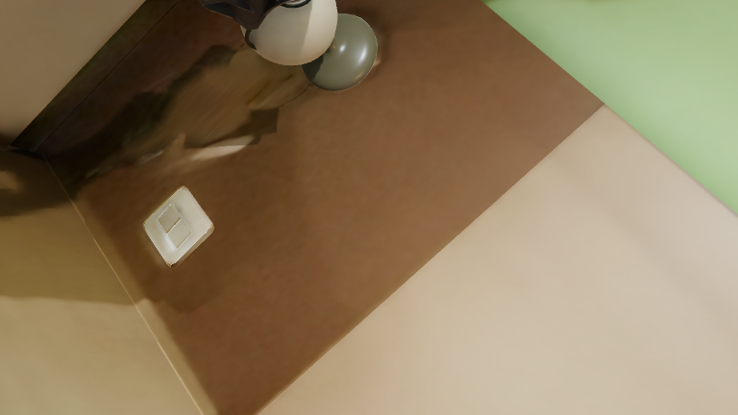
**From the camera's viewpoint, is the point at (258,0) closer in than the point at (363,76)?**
Yep.

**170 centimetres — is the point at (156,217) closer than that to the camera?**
Yep.

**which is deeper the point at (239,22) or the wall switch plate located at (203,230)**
The wall switch plate located at (203,230).

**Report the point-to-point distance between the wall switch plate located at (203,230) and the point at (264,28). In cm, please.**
28.9 centimetres.

